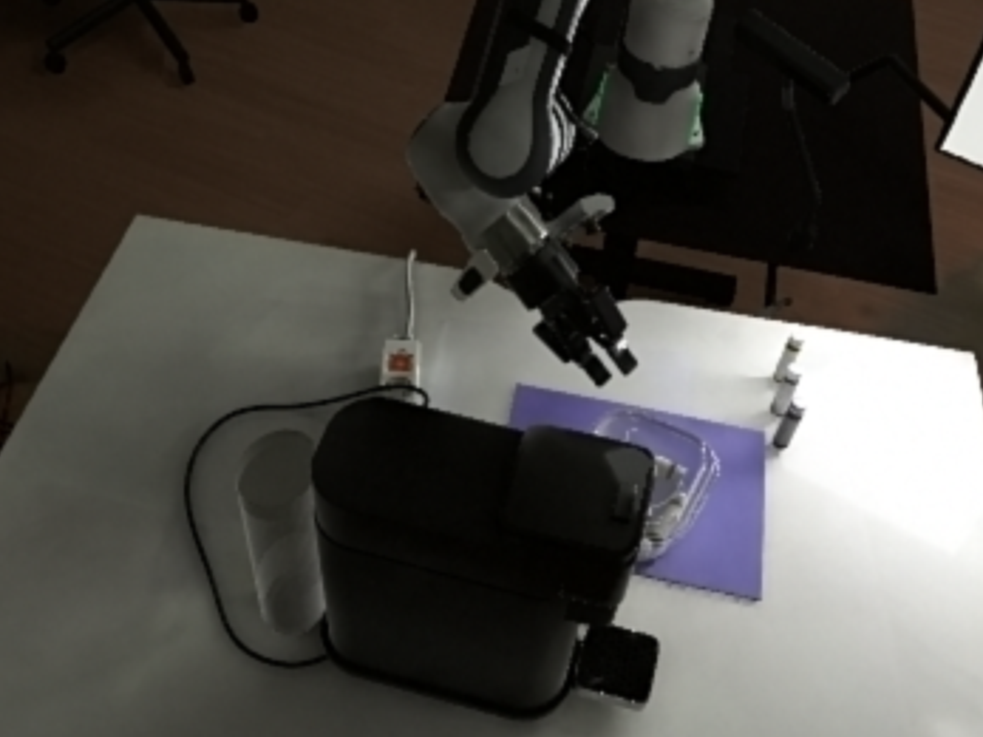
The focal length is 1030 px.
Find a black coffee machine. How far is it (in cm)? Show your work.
Pixel: (451, 559)
Edge pixels: (314, 522), (625, 594)
Apparent span = sqrt((625 - 314)**2 + (594 - 522)**2) = 319 px
Real span ~ 27.3 cm
Distance from the camera = focal length * real span / apparent span = 1030 * 27.3 / 319 = 88.1 cm
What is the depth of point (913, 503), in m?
1.292
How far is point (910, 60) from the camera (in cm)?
190.3
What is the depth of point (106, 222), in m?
2.572
